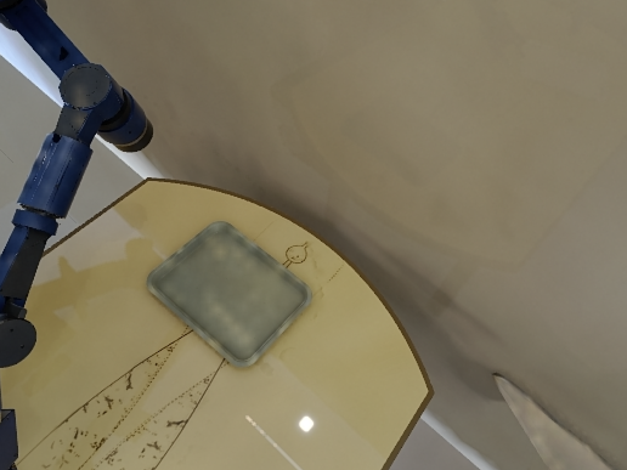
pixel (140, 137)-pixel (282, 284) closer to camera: Pixel (140, 137)
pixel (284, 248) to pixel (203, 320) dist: 24 centimeters
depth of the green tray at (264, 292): 100 centimeters
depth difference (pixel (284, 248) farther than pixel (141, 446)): 24 centimeters
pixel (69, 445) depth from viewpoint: 82 centimeters
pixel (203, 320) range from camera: 95 centimeters
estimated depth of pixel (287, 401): 88 centimeters
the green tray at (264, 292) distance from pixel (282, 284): 4 centimeters
